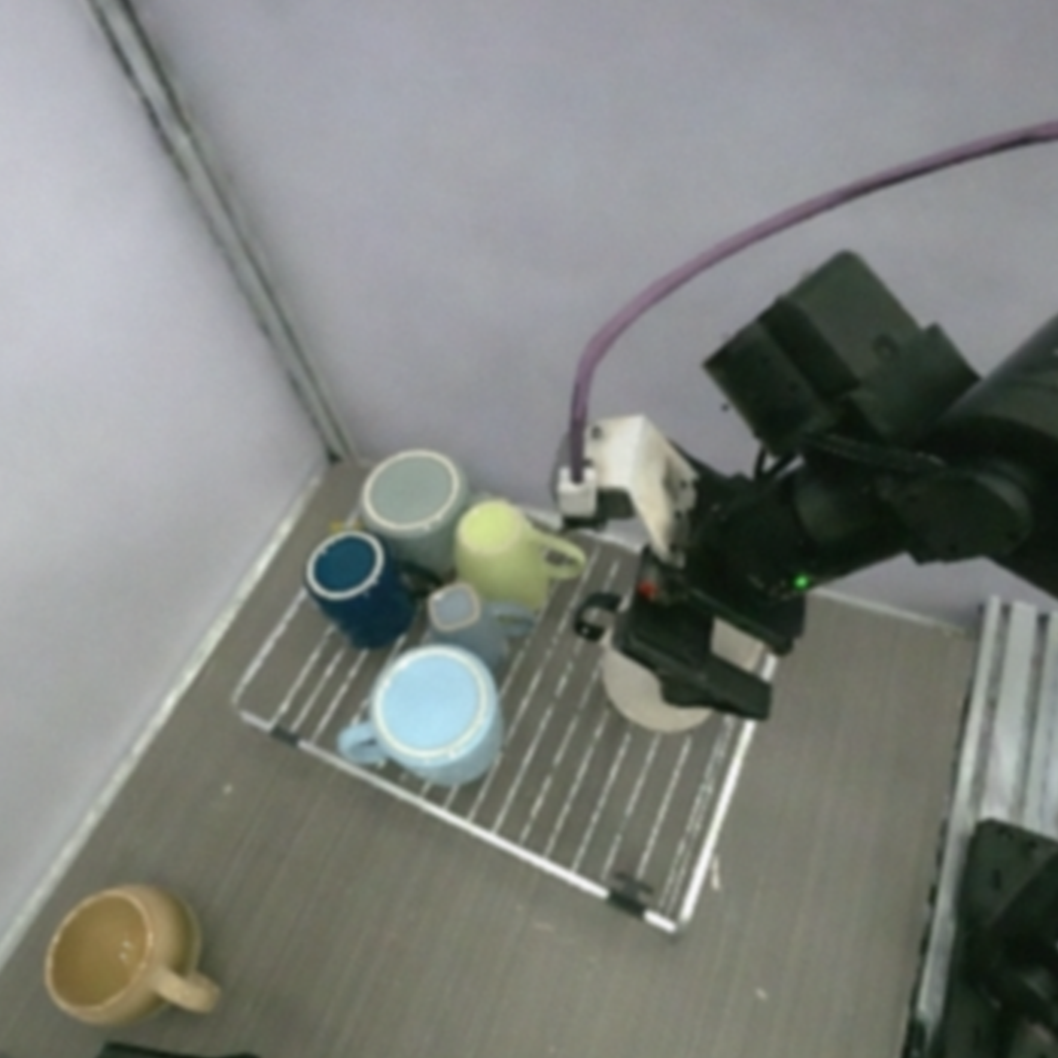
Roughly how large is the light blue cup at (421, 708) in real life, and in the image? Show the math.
Actual span ≈ 11.0 cm
Opposite edges: (371, 695), (504, 731)
Span in pixels = √((504 - 371)² + (731 - 695)²) = 138 px
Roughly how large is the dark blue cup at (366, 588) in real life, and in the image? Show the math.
Actual span ≈ 11.3 cm
Opposite edges: (314, 547), (410, 623)
Span in pixels = √((410 - 314)² + (623 - 547)²) = 122 px
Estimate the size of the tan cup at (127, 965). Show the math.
Actual span ≈ 10.0 cm
Opposite edges: (115, 888), (137, 1020)
Span in pixels = √((137 - 115)² + (1020 - 888)²) = 134 px
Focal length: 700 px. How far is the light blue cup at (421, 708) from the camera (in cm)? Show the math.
Depth = focal length · actual span / span in pixels = 700 · 11.0 / 138 = 55.8 cm
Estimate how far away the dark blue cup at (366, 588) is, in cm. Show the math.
Depth = focal length · actual span / span in pixels = 700 · 11.3 / 122 = 64.8 cm
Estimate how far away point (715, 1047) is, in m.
0.52
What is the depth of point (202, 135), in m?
0.57
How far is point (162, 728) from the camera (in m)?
0.72
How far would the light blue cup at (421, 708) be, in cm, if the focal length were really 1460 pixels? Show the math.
Depth = focal length · actual span / span in pixels = 1460 · 11.0 / 138 = 116.4 cm
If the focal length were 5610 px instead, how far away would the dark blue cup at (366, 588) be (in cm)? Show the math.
Depth = focal length · actual span / span in pixels = 5610 · 11.3 / 122 = 519.6 cm
